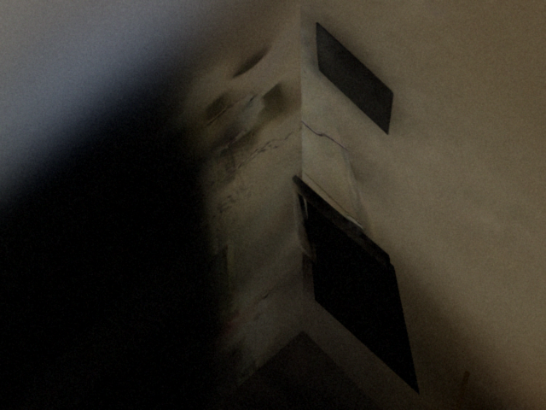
Question: Of point (470, 242) and point (425, 384), which one is farther from the camera?
Answer: Farther: point (425, 384)

Question: is point (106, 318) closer than 7 ft to the camera
(yes/no)
Answer: no

Question: Estimate the distance from the camera to point (240, 141).
Answer: Maybe 10.0 ft.

Question: Point (314, 196) and point (106, 318): distance?
Answer: approx 1.7 ft

Question: What's the z-distance of point (314, 196) from the camera?
Answer: Approximately 11.0 ft.

Question: How far would I have to move to get from point (425, 384) to point (224, 251) in a straight line?
Answer: Approximately 2.1 ft.

Question: What's the camera's distance to point (336, 101)?
Answer: The depth is 9.8 ft.

Question: How far is point (224, 251) from me, looking through this camera?
Answer: Its depth is about 11.2 ft.

